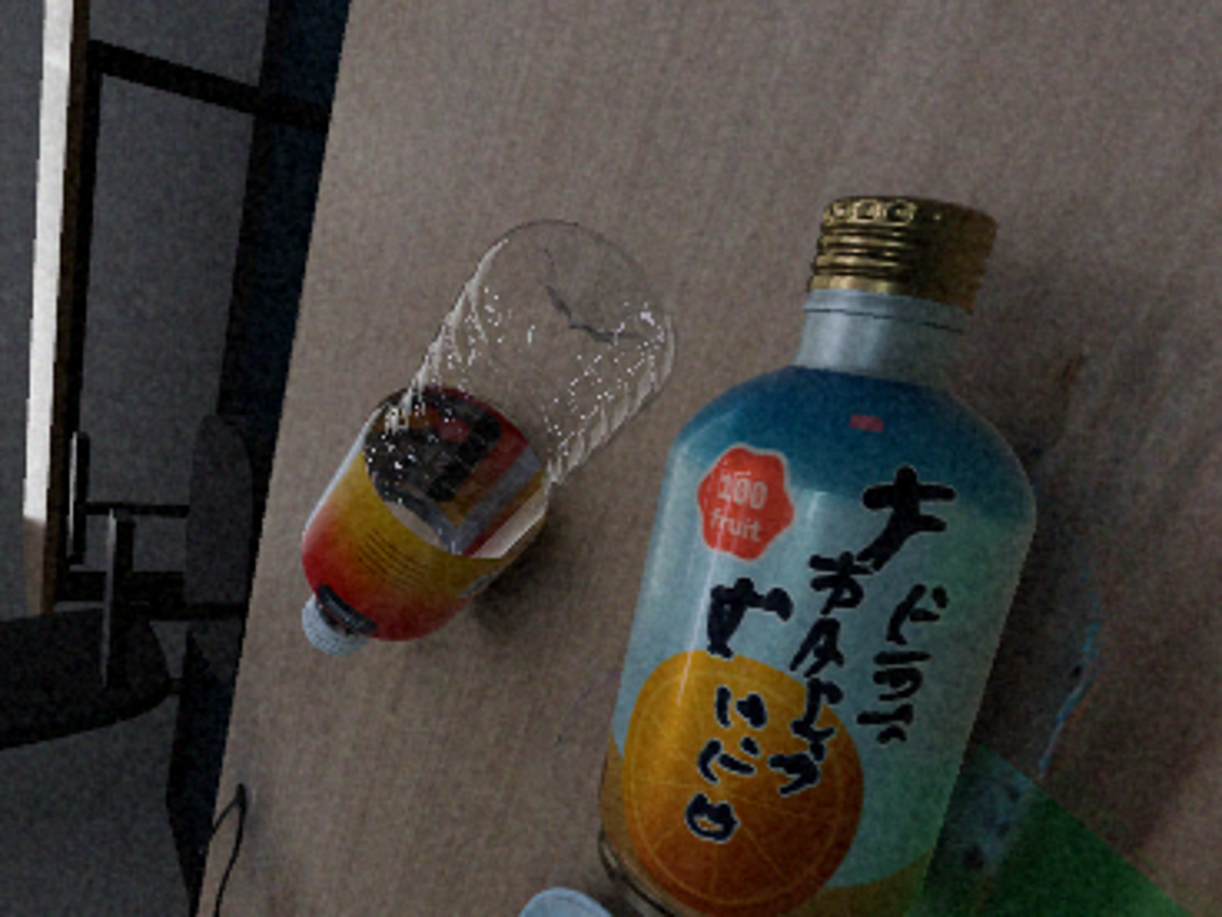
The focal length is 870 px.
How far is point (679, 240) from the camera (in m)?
0.25
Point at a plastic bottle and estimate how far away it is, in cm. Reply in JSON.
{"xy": [439, 450], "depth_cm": 24.5}
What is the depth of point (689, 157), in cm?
24.5
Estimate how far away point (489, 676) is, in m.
0.34
